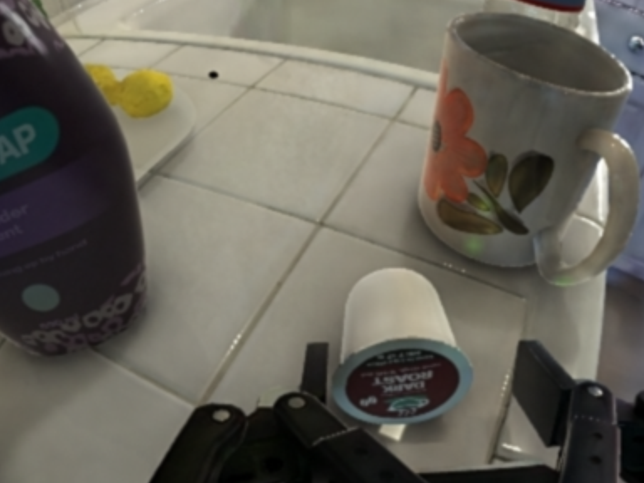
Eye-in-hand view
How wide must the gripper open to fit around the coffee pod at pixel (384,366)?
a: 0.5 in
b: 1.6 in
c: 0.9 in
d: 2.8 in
b
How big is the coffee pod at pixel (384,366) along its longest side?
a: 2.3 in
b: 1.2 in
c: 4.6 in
a
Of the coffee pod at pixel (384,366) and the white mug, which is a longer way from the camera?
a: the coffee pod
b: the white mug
b
